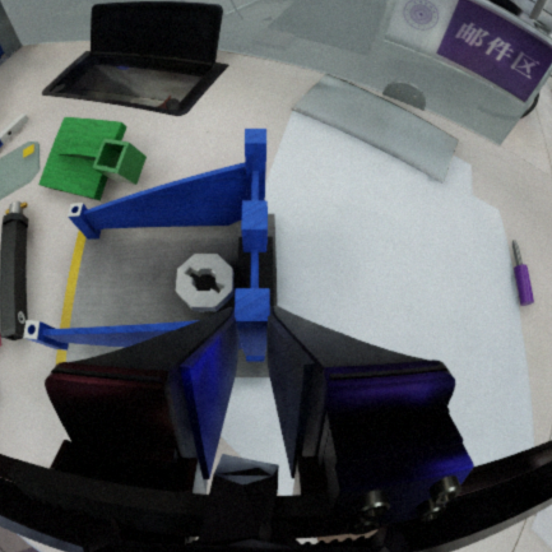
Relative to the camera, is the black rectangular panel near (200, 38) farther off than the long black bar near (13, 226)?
Yes
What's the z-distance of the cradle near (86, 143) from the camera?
272 mm
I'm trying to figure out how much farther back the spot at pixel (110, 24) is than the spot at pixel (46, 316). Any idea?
113 mm
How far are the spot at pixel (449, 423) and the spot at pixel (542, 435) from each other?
307 mm
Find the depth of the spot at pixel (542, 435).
220 mm
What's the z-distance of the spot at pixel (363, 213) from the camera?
291 mm
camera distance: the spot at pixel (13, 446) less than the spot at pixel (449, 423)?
No
